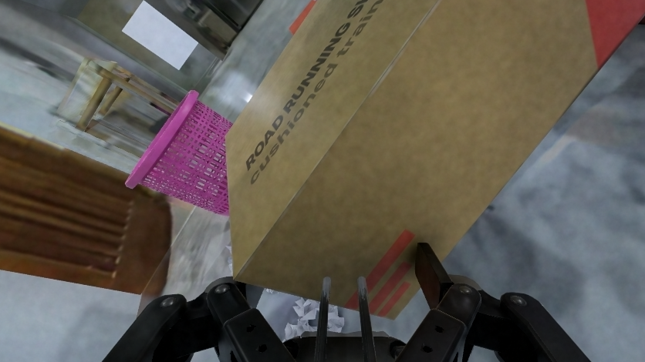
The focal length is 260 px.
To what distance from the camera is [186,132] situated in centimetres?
68.8

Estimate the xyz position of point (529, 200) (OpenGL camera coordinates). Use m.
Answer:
(0.257, -0.023, -0.300)

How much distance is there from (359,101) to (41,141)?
144.8 cm

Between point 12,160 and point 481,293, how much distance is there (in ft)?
4.959

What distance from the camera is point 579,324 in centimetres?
22.9

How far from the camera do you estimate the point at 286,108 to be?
6.74 inches

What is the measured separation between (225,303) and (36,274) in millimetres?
1494

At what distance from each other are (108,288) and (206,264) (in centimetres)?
65.2

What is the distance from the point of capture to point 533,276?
268 millimetres

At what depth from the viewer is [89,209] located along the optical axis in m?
1.163

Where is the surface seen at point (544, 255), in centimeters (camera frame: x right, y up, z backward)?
(24.5, -8.1, -26.9)

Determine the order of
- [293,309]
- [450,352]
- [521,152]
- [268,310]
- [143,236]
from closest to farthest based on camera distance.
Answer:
[450,352] < [521,152] < [293,309] < [268,310] < [143,236]

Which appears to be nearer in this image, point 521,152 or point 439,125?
point 439,125

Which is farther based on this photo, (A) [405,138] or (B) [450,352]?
(A) [405,138]

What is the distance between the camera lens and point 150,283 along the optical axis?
4.266 ft

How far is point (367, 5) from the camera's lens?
144mm

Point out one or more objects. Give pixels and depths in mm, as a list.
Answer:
- pink plastic waste basket [143, 163]: 652 mm

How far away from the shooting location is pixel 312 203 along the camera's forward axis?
0.110 m
